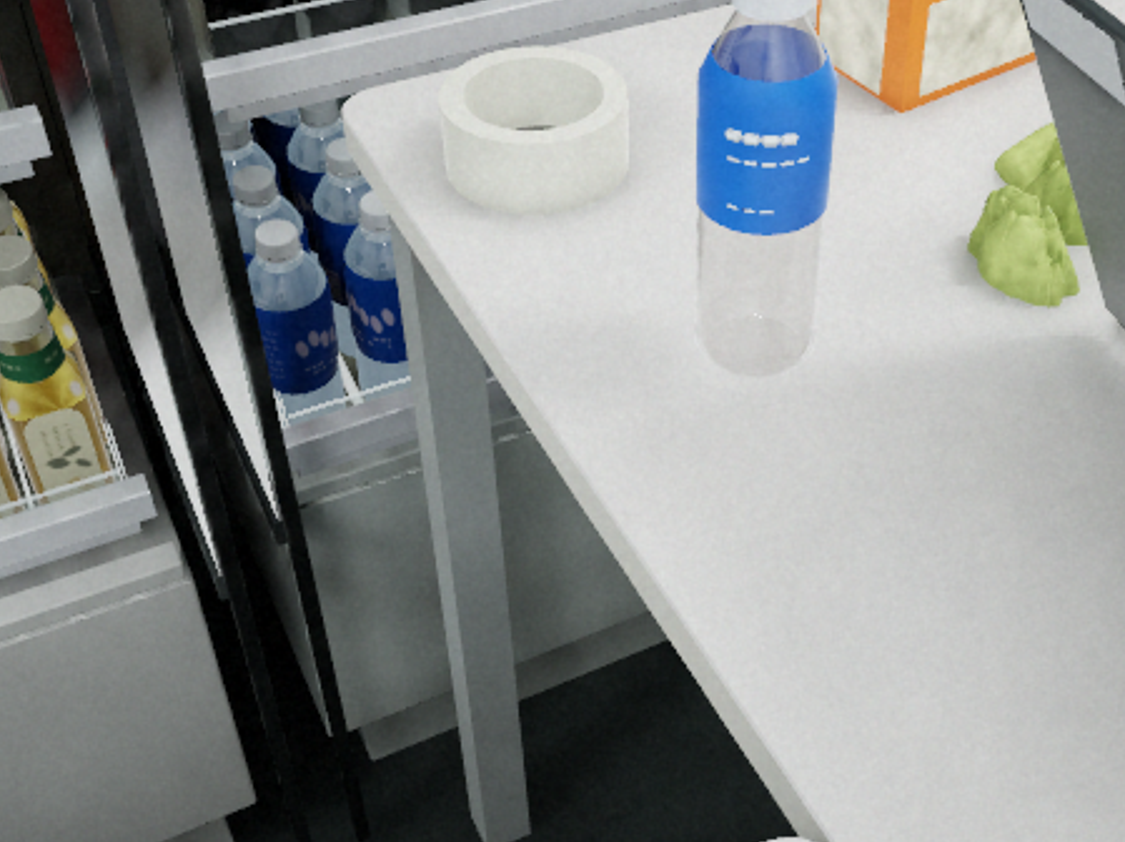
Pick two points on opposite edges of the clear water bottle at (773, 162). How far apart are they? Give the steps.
Physical size ≈ 6.0 cm
Opposite edges: (696, 162), (831, 163)
Size in the image = √((831 − 696)² + (163 − 162)²) = 135 px
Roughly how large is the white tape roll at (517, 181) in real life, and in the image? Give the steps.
Physical size ≈ 10.3 cm
Opposite edges: (440, 131), (628, 131)
Size in the image = 628 − 440 = 188 px
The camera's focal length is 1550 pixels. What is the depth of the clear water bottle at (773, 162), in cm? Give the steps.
Distance from the camera = focal length × physical size / size in the image = 1550 × 6.0 / 135 = 68.9 cm
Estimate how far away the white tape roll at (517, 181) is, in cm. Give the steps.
Distance from the camera = focal length × physical size / size in the image = 1550 × 10.3 / 188 = 84.9 cm
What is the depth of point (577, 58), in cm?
89.6
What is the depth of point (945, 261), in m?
0.84
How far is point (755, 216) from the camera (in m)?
0.69
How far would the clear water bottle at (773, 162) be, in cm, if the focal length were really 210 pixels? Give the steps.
Distance from the camera = focal length × physical size / size in the image = 210 × 6.0 / 135 = 9.3 cm
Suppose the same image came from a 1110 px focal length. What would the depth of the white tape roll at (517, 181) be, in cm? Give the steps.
Distance from the camera = focal length × physical size / size in the image = 1110 × 10.3 / 188 = 60.8 cm
